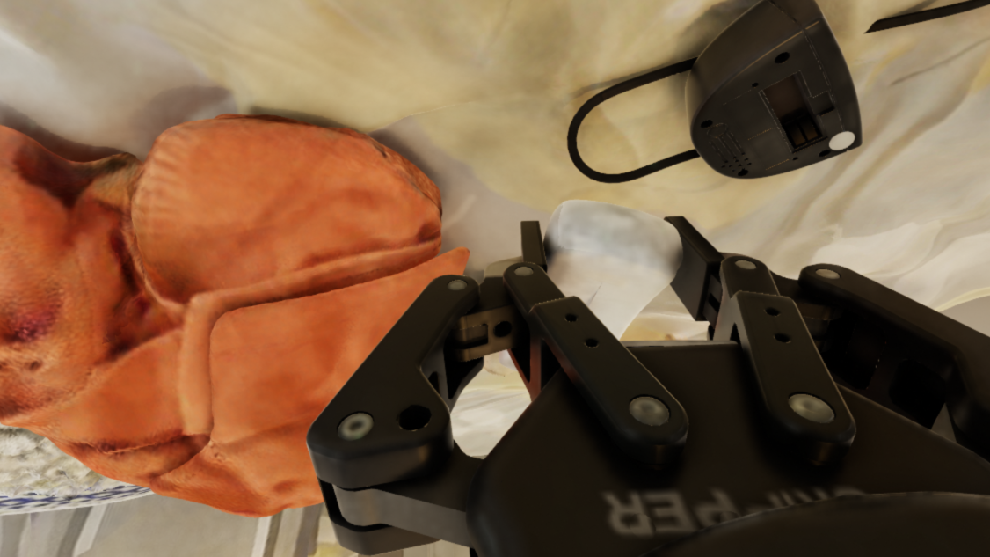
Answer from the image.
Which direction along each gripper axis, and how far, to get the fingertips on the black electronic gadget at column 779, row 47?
0.075 m to the right / 0.068 m up / 0.039 m forward
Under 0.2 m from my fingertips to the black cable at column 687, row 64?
yes
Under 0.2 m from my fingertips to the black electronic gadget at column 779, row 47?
yes
